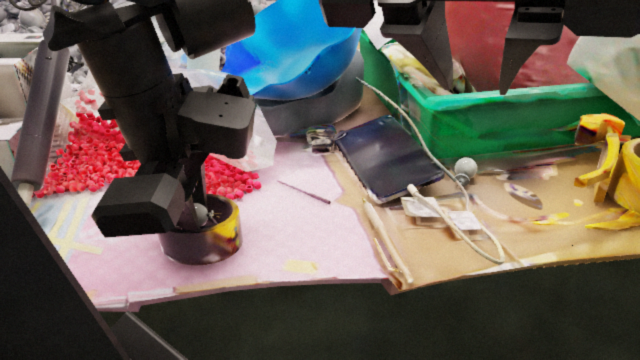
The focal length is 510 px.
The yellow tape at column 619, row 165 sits 570 millimetres from the camera.
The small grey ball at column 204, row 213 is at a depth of 487 millimetres.
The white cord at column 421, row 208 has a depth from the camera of 547 millimetres.
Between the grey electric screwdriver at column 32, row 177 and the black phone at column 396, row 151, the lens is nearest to the grey electric screwdriver.
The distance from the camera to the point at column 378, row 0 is 316 millimetres.
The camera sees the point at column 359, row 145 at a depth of 666 millimetres.
